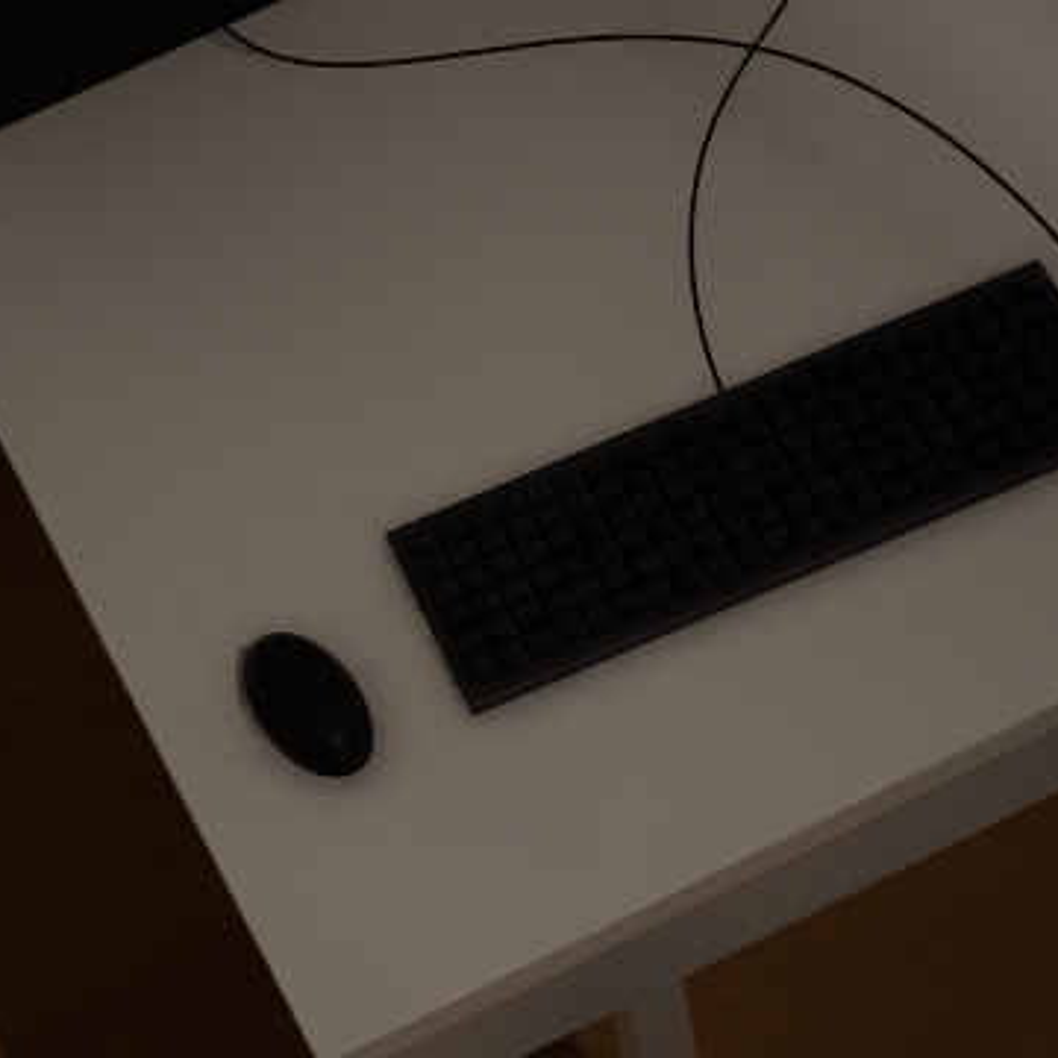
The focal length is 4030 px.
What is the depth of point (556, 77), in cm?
258.6
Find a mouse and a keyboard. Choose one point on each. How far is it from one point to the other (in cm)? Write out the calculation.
Mouse: at (327, 718), depth ≈ 232.8 cm
Keyboard: at (985, 348), depth ≈ 240.6 cm
Difference across the image ≈ 45.0 cm
Depth difference = 240.6 - 232.8 = 7.8 cm
Straight-line distance = √(difference across the image² + depth difference²) = √(45.0² + 7.8²) = 45.7 cm
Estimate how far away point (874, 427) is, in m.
2.393
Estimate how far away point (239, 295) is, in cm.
253.7
